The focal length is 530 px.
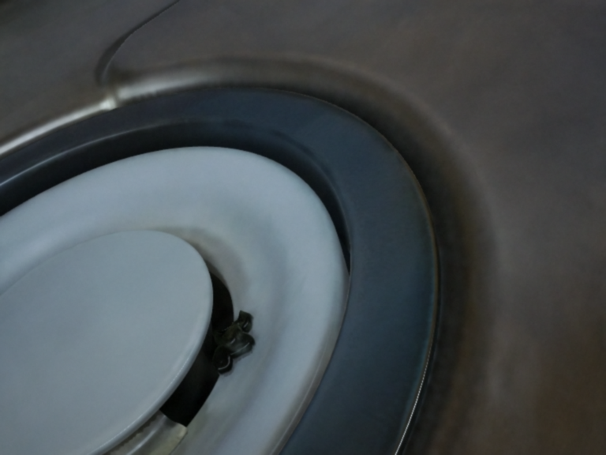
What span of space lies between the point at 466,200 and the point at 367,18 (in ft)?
0.304

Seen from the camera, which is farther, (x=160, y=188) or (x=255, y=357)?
(x=160, y=188)

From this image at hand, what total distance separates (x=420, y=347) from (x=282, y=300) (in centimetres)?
4.4

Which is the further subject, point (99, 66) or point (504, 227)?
point (99, 66)

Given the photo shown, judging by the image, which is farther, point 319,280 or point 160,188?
point 160,188

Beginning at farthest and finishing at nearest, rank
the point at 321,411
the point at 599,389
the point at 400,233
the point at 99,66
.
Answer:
the point at 99,66 → the point at 400,233 → the point at 321,411 → the point at 599,389

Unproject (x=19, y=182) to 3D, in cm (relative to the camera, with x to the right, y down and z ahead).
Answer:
(-9.9, -1.6, 18.4)

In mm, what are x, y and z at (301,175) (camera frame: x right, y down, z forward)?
(-1, -15, 158)

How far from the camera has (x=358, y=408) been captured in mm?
86

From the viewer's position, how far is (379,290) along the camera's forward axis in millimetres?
102

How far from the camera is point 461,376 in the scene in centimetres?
7.7

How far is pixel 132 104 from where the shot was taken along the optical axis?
0.640 ft

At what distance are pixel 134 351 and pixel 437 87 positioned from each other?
0.097 m

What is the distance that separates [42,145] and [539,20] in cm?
16.8

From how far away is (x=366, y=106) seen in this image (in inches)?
5.67

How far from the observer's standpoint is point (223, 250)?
0.157 metres

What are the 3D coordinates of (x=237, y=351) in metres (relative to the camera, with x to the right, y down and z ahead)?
(-0.015, 0.029, 0.124)

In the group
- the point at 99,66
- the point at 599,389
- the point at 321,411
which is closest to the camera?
the point at 599,389

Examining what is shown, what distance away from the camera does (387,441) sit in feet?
0.264

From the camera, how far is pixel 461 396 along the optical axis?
7.4 centimetres

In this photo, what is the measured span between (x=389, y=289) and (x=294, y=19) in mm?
123

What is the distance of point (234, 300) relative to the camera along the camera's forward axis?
5.59 inches
